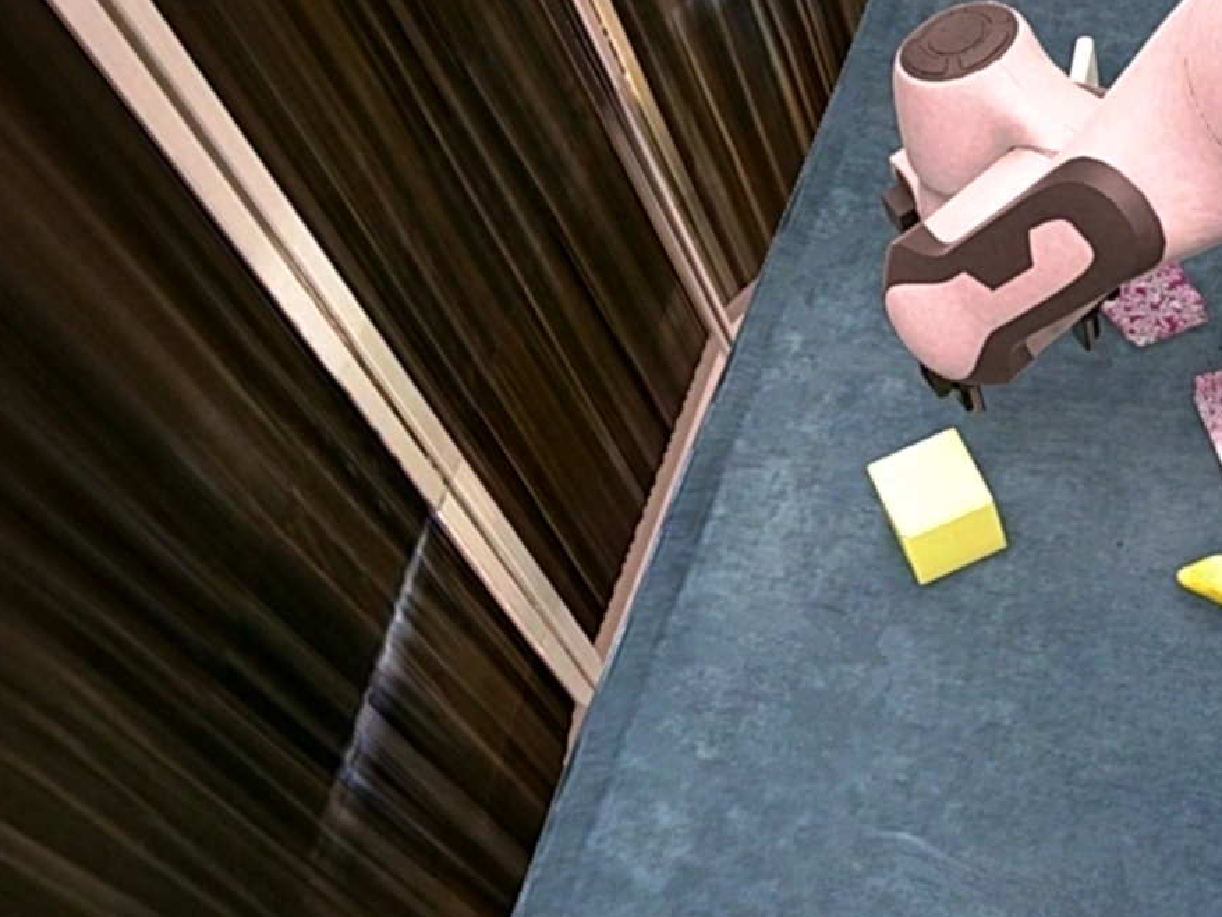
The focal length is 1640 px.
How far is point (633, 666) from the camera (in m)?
1.249
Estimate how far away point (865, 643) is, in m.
1.206
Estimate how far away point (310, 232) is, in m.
1.357
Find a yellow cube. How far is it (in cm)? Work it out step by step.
Location: (938, 473)
Opposite edges: (912, 446), (965, 564)
Size in the image = √((965 − 912)² + (564 − 446)²) = 129 px
Physical size ≈ 9.6 cm
Distance = focal length × physical size ÷ size in the image = 1640 × 9.6 ÷ 129 = 122.0 cm
